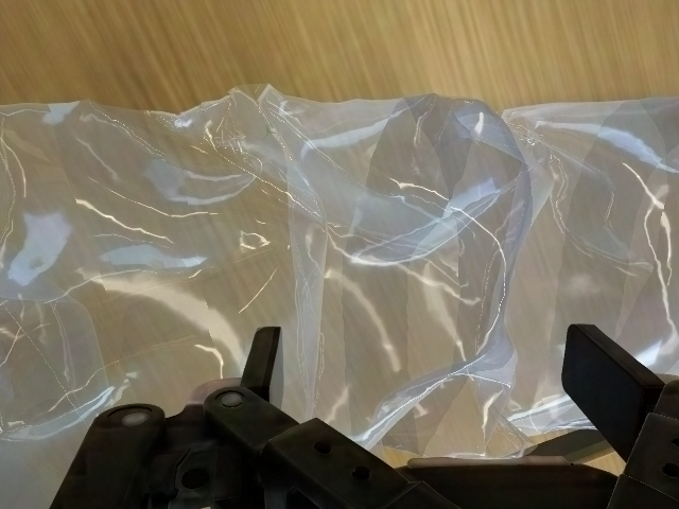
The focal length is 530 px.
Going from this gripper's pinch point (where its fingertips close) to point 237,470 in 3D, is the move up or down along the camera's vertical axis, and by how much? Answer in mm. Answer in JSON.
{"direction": "down", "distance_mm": 18}

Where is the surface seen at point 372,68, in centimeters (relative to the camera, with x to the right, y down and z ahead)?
(1.4, -7.8, 22.0)

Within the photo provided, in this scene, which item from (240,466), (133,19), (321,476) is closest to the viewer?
(321,476)

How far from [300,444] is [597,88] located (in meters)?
0.208

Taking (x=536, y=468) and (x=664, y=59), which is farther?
(x=664, y=59)

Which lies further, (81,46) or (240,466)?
(81,46)

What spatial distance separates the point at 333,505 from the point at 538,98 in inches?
7.88

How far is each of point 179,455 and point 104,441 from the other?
15mm

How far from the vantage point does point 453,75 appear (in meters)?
0.222

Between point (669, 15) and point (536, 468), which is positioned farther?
point (669, 15)

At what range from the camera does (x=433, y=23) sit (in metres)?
0.216

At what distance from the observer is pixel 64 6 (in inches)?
8.25

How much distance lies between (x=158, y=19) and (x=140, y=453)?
18.0cm

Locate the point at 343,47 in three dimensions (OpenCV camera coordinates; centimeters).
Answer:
(0.2, -8.6, 21.8)

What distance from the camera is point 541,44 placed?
0.721 feet

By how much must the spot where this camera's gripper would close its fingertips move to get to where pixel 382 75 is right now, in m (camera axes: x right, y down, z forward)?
(-0.007, -0.101, 0.050)

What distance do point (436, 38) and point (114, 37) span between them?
13.2cm

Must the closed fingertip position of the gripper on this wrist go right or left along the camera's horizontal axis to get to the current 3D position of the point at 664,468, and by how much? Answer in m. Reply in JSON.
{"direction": "right", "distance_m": 0.027}

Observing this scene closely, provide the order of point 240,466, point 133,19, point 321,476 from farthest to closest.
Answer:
point 133,19 → point 240,466 → point 321,476

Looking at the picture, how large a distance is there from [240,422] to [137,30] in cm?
17.7

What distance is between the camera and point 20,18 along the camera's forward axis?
0.690 feet

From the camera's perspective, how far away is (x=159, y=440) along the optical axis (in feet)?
0.332

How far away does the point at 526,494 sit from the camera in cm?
8.8

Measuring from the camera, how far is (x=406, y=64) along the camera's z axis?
22.0 cm

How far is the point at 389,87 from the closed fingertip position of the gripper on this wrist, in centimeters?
11.0

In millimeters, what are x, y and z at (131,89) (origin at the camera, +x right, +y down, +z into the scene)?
(-87, -69, 219)

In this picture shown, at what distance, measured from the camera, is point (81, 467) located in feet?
0.294
